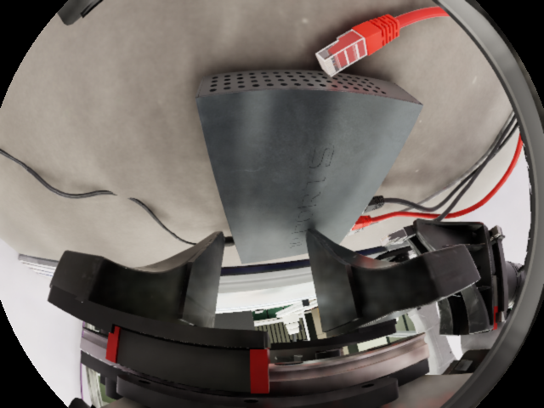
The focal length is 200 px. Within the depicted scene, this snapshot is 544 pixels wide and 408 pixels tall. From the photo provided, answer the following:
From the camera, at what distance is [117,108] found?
6.8 cm

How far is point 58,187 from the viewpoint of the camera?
0.287ft

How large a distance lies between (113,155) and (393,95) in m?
0.149

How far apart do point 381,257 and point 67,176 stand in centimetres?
50.8

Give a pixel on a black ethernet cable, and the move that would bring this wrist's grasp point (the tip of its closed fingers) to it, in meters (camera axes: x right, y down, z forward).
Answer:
(485, 161), offset (0.270, -0.070, -0.005)

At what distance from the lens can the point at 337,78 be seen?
2.79 inches

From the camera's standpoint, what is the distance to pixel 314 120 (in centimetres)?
7.0

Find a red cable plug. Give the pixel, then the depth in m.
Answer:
(378, 29), 0.049 m

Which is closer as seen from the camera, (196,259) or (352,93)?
(352,93)

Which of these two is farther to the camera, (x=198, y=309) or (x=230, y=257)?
(x=230, y=257)

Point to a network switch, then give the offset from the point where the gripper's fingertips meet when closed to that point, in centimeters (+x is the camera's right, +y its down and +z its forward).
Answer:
(296, 184), offset (1.9, -2.8, -4.3)

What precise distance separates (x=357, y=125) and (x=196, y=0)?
84 mm

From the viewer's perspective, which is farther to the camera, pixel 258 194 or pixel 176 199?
pixel 176 199

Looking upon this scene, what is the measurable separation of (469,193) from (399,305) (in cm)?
41.7

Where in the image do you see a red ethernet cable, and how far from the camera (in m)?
(454, 214), 0.150 m

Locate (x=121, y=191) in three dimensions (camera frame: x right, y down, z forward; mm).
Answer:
(-105, -9, 112)

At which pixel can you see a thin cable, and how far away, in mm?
(73, 196), 89 mm

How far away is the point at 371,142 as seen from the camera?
0.084 metres

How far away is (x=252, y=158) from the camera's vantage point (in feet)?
0.266

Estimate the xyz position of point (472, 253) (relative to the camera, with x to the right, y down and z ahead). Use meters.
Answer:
(0.188, 0.047, 0.114)

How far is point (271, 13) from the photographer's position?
5.2 cm

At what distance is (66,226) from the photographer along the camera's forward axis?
0.123 meters
